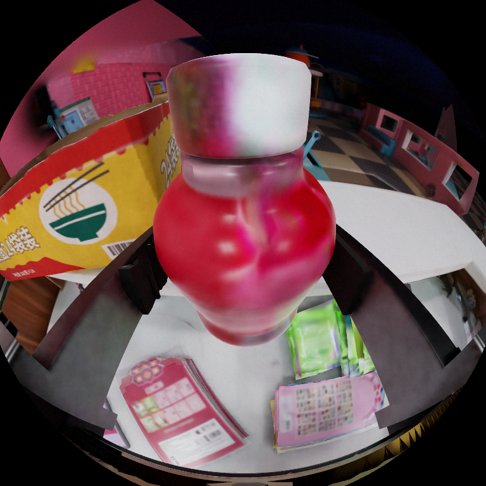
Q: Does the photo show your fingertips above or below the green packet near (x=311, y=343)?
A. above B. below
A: A
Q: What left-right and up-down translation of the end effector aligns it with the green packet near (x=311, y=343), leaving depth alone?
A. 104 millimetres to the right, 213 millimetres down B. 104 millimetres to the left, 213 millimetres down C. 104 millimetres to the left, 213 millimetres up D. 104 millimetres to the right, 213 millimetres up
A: A
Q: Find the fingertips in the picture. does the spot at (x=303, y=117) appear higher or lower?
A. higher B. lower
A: A
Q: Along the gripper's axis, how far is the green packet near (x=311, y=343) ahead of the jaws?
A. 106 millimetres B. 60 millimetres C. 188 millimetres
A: B
